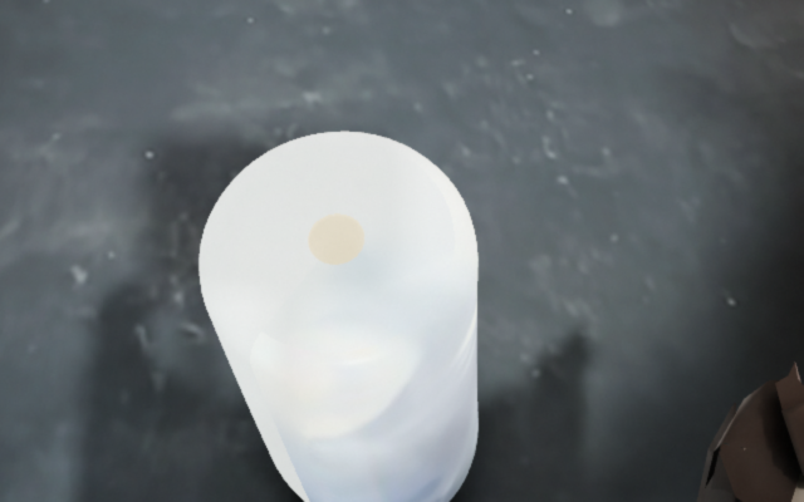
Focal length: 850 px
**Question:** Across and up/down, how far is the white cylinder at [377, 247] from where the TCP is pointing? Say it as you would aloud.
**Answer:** right: six millimetres, then up: two millimetres

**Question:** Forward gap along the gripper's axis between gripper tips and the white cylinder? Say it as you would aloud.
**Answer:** forty-one millimetres

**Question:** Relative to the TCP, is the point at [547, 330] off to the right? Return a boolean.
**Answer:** true

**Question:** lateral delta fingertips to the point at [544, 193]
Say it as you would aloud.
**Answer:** right: fifty-six millimetres

